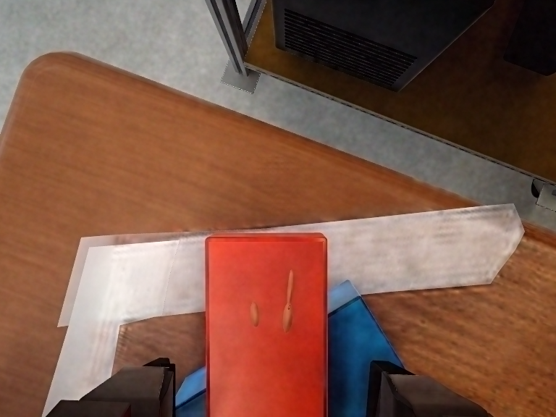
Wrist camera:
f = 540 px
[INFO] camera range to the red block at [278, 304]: 12.4 cm
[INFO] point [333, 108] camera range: 82.0 cm
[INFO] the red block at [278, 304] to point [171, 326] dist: 5.6 cm
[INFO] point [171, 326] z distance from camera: 16.7 cm
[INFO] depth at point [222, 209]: 16.5 cm
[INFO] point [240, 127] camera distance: 16.6 cm
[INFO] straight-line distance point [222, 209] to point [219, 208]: 0.1 cm
